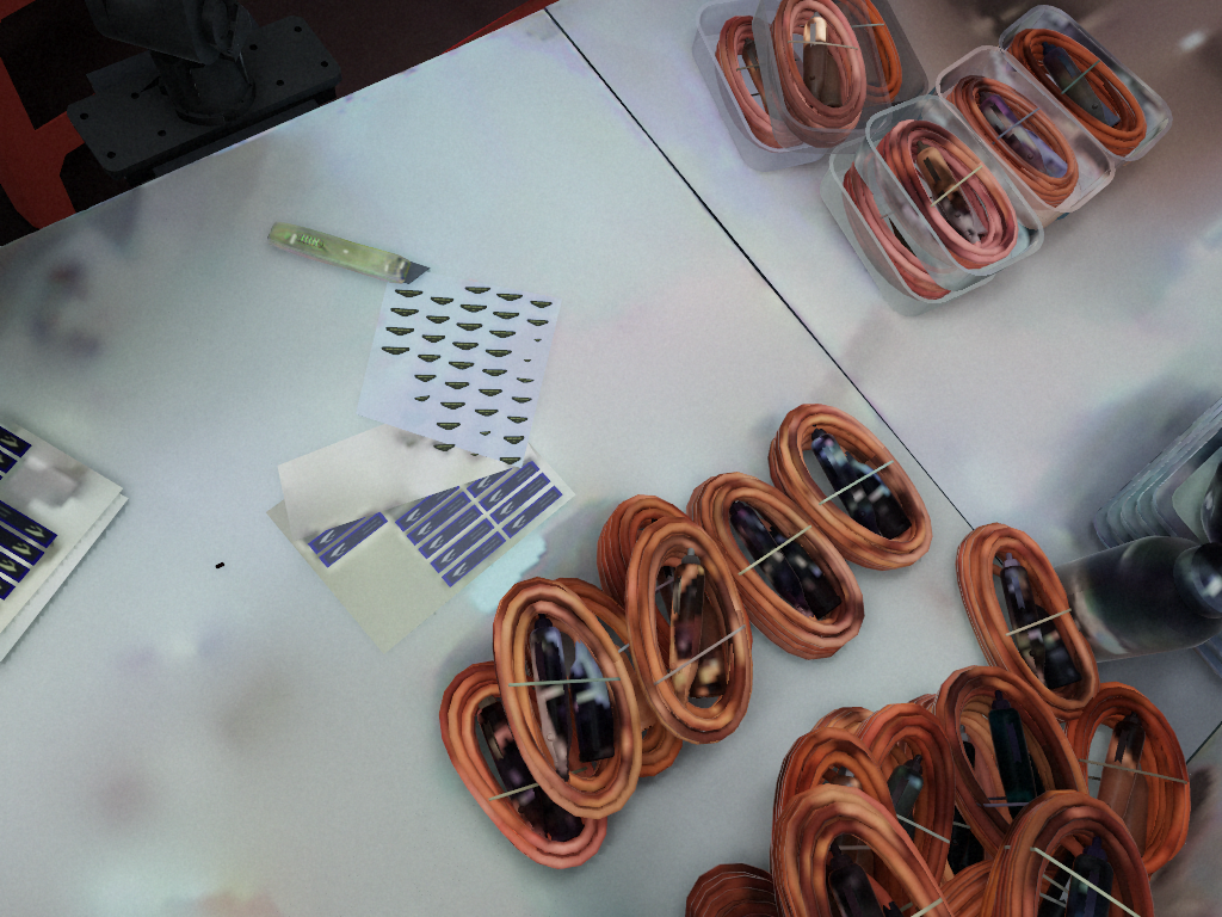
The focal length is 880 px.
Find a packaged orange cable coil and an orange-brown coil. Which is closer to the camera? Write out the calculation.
Packaged orange cable coil: at (1001, 112), depth ≈ 76.6 cm
Orange-brown coil: at (876, 536), depth ≈ 64.6 cm
Compare the depths: 64.6 < 76.6
Closer to the camera: orange-brown coil
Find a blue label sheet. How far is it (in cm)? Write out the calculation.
Pixel: (340, 503)
Edge pixels: (361, 432), (479, 574)
Span in pixels = √((479 − 361)² + (574 − 432)²) = 185 px
Physical span ≈ 13.5 cm
Depth = focal length × physical span / span in pixels = 880 × 13.5 / 185 = 64.2 cm
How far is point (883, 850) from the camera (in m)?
0.457
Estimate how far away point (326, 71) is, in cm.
72.3
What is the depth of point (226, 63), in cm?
64.9
